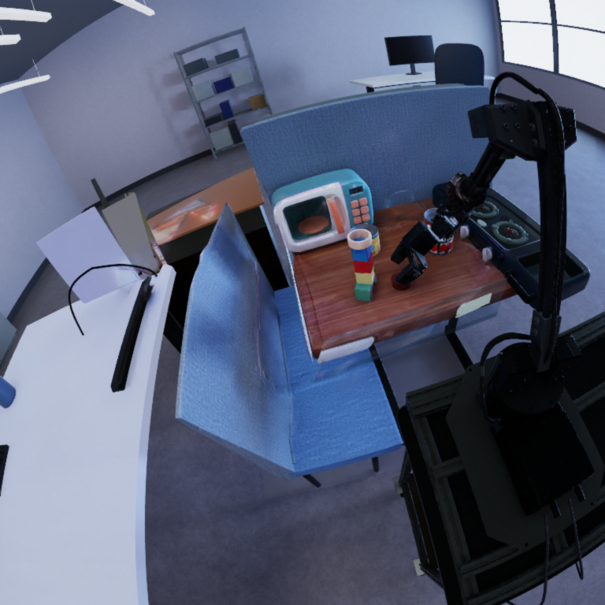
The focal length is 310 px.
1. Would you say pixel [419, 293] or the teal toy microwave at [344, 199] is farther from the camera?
the teal toy microwave at [344, 199]
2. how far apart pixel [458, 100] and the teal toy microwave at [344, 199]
42.9 cm
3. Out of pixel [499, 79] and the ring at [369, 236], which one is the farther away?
the ring at [369, 236]
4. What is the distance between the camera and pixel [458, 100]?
60.6 cm
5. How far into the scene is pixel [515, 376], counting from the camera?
25.9 cm
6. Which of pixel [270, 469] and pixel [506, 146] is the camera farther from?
pixel [270, 469]
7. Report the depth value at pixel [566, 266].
48.6 cm
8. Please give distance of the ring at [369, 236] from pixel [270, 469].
51.4 cm
